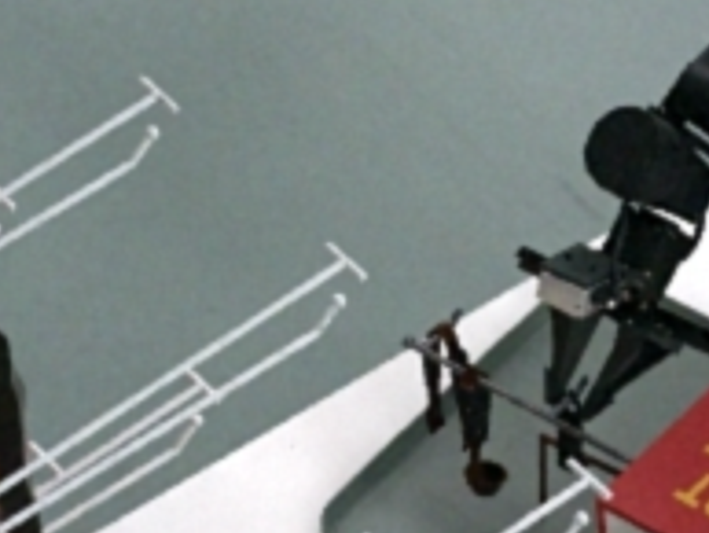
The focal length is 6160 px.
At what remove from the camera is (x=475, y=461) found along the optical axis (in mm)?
4566

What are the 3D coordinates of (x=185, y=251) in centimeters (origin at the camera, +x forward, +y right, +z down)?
(595.1, -16.3, -1.4)

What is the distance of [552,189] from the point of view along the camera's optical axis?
5.968 metres

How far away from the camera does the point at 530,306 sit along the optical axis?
15.757 ft

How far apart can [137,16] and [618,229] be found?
1.777 metres

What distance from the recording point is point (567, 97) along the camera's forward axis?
19.879 feet

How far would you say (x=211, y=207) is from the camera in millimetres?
5992

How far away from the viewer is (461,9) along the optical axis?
242.70 inches

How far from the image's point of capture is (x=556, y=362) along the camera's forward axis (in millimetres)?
4495

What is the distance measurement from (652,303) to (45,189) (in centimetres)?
163.8

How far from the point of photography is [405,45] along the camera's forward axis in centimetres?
613.3

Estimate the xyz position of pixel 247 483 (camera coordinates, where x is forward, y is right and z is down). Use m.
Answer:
(4.694, -0.081, 0.165)

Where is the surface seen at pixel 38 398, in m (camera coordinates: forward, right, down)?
(5.827, -0.299, 0.125)

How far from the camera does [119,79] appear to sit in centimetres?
613.6
